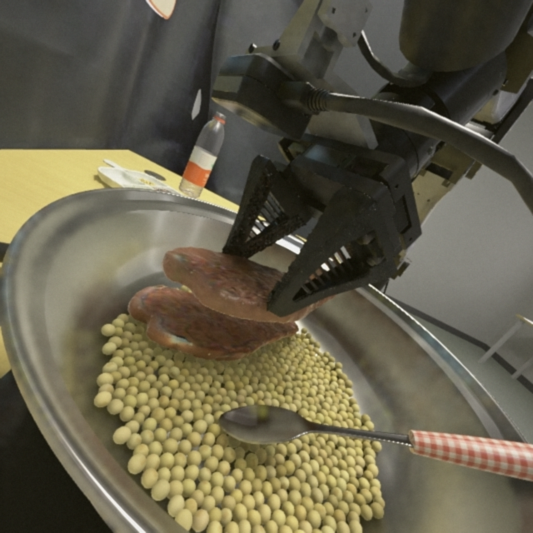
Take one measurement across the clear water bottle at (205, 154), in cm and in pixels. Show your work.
Physical size: about 6.0 cm
Endpoints: (193, 150), (215, 159)
Apparent size = sqrt((215 - 193)^2 + (159 - 150)^2) = 24 px
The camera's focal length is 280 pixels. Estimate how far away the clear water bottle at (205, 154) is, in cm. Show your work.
Depth = focal length * physical size / apparent size = 280 * 6.0 / 24 = 70.0 cm
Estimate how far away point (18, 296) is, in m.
0.08
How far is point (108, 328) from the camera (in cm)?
15.9
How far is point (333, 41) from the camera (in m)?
0.12
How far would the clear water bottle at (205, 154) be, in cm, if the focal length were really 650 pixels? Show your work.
Depth = focal length * physical size / apparent size = 650 * 6.0 / 24 = 162.5 cm
